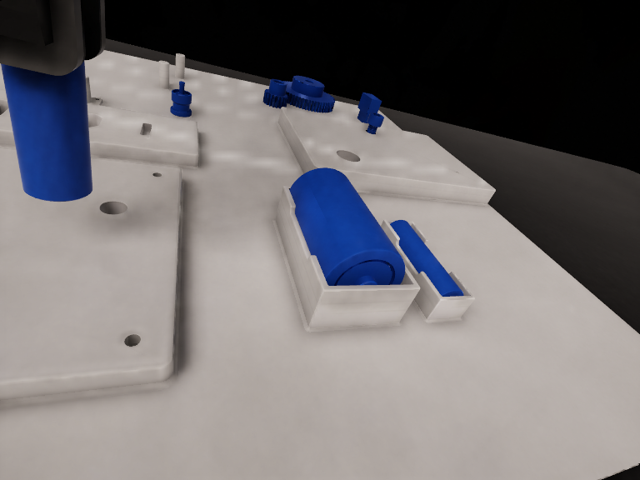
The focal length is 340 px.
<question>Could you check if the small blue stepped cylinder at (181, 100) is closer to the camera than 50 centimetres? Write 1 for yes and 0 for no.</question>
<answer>1</answer>
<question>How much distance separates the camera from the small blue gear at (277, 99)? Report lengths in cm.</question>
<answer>Its depth is about 30.8 centimetres.</answer>
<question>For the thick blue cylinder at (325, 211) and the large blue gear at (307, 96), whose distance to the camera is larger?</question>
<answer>That would be the large blue gear.</answer>
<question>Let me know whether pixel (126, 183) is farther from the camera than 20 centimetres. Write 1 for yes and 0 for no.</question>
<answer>0</answer>
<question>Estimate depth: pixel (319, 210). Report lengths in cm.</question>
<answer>13.1 centimetres, roughly.</answer>
